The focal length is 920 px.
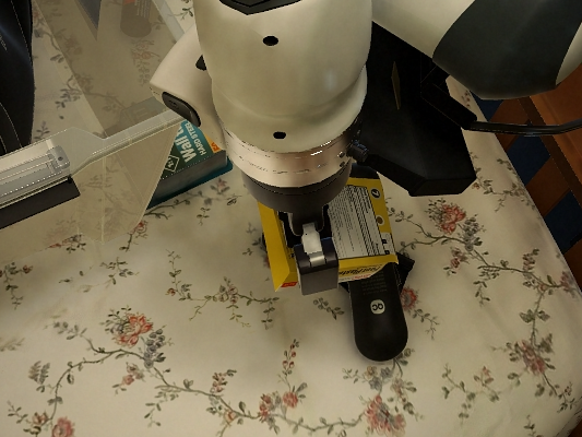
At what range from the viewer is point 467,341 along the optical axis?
36.22 inches

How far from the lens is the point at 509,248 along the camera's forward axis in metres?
0.972

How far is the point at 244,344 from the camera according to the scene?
34.17 inches

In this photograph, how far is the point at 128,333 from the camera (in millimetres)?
858

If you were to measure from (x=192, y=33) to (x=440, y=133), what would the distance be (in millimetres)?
164

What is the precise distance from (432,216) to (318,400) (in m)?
0.238

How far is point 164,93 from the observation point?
1.810 feet

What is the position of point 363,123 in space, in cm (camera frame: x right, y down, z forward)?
(4.4, -5.8, 56.3)

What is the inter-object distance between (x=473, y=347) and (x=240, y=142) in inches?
19.23

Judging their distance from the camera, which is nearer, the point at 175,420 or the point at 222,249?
the point at 175,420

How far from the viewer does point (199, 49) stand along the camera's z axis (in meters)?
0.555

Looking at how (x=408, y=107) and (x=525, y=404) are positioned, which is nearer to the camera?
(x=408, y=107)

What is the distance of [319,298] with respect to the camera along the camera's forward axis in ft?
2.978

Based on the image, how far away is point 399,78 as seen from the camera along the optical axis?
566 mm

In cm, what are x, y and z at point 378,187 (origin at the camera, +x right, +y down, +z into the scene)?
(7.3, -2.6, 76.7)

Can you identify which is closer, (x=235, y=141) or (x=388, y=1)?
(x=388, y=1)

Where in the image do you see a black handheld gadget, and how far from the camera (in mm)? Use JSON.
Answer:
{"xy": [389, 323], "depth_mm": 868}

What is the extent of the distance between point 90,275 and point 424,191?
0.437 metres
